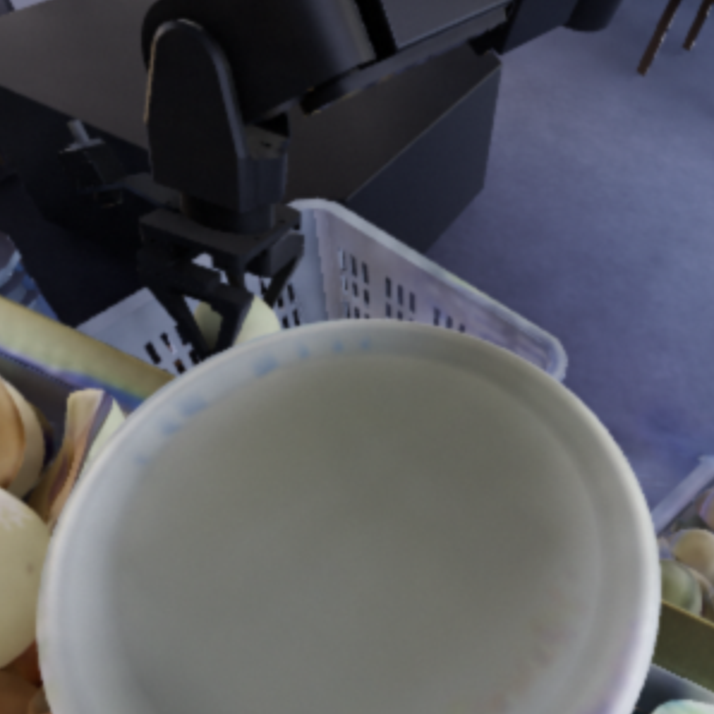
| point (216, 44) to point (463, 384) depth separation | 261 millimetres |
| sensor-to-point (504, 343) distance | 545 millimetres |
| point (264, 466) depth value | 73 millimetres |
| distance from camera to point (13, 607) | 169 millimetres |
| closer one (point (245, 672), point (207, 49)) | point (245, 672) |
